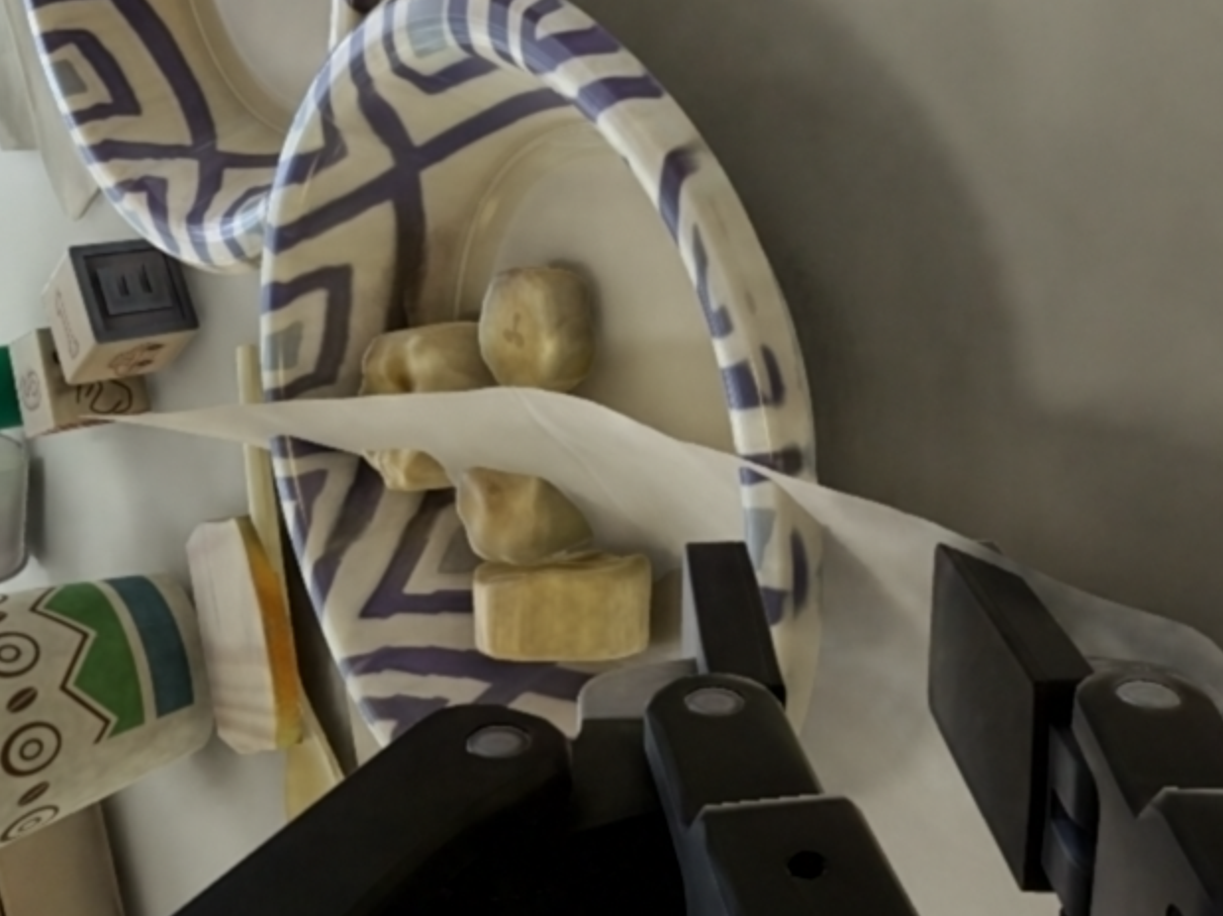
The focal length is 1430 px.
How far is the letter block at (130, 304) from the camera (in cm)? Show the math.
Physical size ≈ 4.3 cm
Edges: (47, 319), (189, 295)
Apparent size = √((189 - 47)² + (319 - 295)²) = 144 px
Depth = focal length × physical size / apparent size = 1430 × 4.3 / 144 = 42.7 cm
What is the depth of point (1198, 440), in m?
0.180
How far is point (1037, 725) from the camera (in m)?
0.131
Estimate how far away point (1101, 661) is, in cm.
14.2
